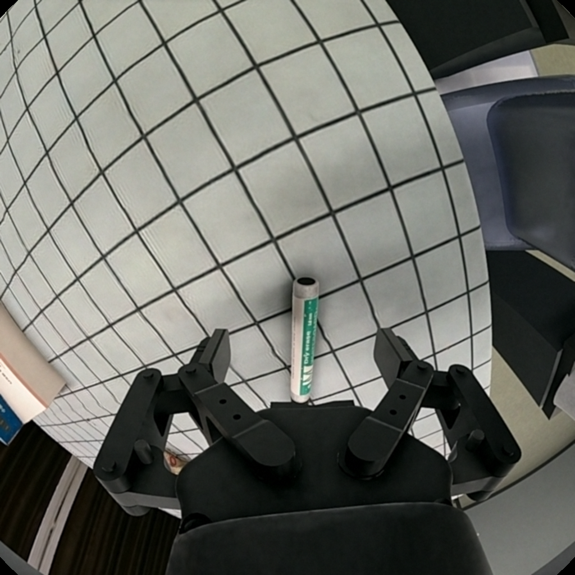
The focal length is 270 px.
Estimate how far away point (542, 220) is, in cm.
21.3
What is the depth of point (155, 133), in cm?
12.9
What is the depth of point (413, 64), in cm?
10.9
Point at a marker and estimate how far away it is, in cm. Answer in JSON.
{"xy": [301, 296], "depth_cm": 16.1}
